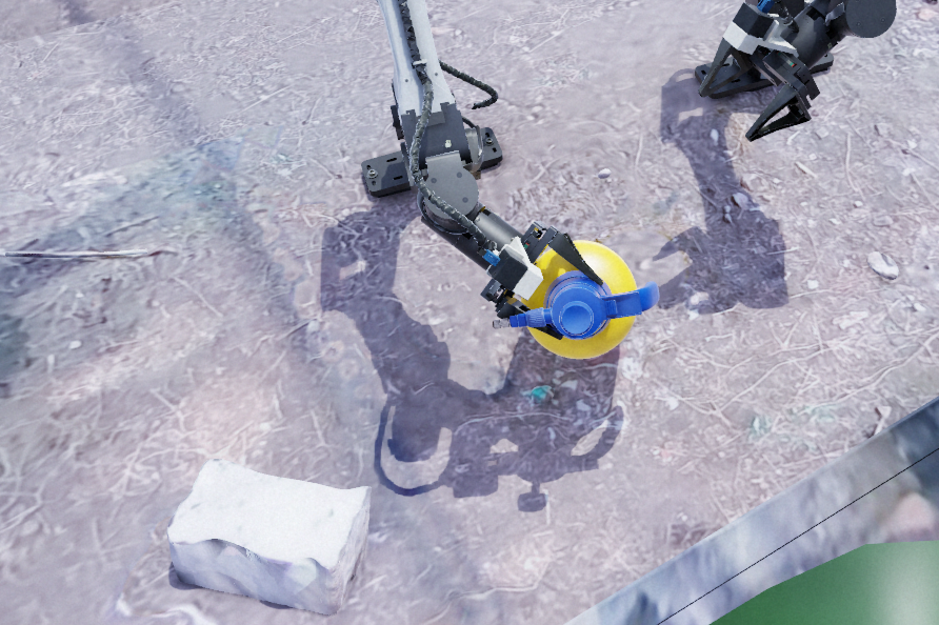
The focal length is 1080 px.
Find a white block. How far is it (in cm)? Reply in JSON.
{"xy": [212, 525], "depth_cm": 120.1}
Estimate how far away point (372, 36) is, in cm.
182.0
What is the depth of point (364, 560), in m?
1.24
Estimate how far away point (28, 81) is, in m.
1.85
